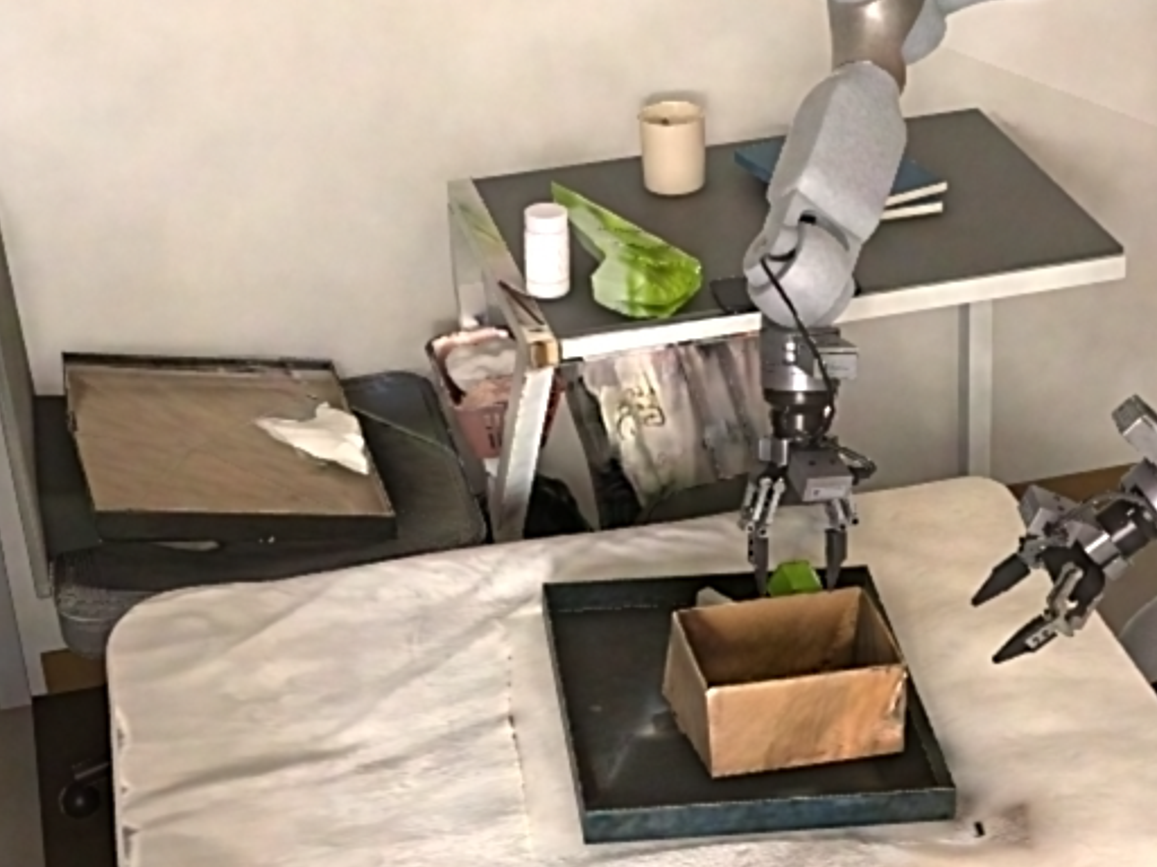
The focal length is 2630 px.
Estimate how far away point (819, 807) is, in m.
2.331
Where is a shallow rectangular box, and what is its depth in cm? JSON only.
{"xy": [170, 484], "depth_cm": 288.9}
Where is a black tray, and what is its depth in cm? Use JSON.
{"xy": [627, 773], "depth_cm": 241.4}
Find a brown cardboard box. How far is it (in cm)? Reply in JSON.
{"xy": [769, 676], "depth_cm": 254.4}
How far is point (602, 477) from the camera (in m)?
3.201
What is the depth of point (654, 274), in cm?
277.6
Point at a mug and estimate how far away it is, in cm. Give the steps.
Location: (667, 125)
Opposite edges: (671, 101), (671, 194)
Apparent span = 194 - 101 = 93 px
Physical span: about 11.4 cm
Distance from the camera = focal length * physical span / apparent span = 2630 * 11.4 / 93 = 322.4 cm
